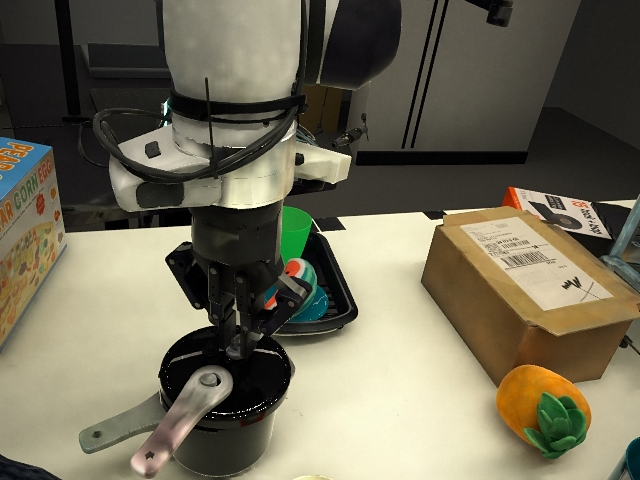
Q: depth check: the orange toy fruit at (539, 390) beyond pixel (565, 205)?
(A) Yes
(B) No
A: B
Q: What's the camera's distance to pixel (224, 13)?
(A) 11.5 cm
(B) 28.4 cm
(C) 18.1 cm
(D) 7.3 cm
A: B
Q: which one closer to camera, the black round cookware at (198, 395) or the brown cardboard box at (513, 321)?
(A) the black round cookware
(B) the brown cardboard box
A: A
